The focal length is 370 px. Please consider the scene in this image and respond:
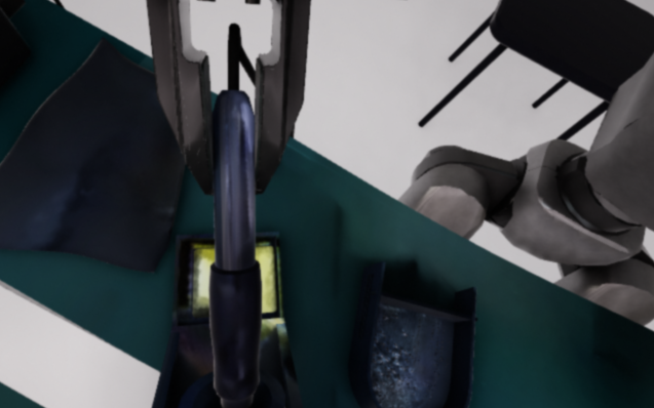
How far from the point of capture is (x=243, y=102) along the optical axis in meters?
0.130

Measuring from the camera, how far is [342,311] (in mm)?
287

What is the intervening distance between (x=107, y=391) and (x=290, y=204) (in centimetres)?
18.0

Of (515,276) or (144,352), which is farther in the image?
(515,276)

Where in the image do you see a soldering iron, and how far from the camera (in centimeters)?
(229, 123), 12.8 centimeters

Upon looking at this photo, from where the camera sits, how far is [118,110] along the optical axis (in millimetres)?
281

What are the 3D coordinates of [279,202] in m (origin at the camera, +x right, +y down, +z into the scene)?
(-0.040, -0.002, 0.304)

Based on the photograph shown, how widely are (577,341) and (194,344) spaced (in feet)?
1.023

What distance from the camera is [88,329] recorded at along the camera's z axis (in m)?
0.242

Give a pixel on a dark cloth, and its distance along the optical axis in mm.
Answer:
(103,173), 265 mm

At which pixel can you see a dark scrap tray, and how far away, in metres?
(417, 384), 0.280 metres

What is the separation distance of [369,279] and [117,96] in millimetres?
251

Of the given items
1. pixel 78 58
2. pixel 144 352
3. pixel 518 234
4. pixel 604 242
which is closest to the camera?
pixel 144 352

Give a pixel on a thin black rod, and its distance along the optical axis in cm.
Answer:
[240,53], 15.0 cm

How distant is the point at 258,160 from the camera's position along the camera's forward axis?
0.134 m

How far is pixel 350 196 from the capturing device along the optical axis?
1.054 feet

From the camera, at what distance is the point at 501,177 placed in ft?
1.448

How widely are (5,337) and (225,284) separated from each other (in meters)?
0.201

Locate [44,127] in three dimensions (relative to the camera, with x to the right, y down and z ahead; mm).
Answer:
(-218, -59, 268)

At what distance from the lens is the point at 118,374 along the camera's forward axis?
0.238 meters

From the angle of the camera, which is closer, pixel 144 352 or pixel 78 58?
pixel 144 352
